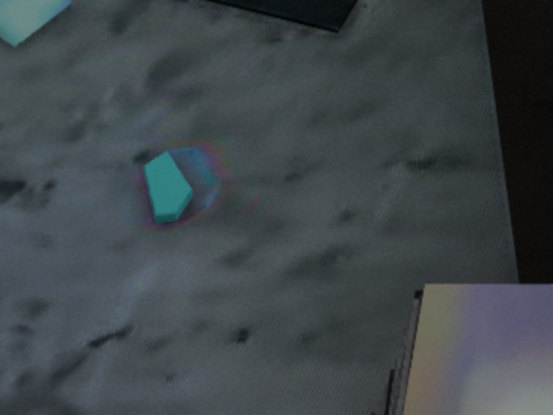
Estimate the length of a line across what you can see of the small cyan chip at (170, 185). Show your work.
Physical size: about 2.7 cm
Edges: (148, 191), (186, 182)
Size in the image = sqrt((186 - 148)^2 + (191 - 182)^2) = 39 px
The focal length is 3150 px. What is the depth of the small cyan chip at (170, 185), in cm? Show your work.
Depth = focal length * physical size / size in the image = 3150 * 2.7 / 39 = 218.1 cm
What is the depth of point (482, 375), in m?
1.801
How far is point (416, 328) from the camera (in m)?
1.836
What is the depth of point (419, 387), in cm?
179.7
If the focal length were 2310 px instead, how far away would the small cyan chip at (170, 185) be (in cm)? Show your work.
Depth = focal length * physical size / size in the image = 2310 * 2.7 / 39 = 159.9 cm
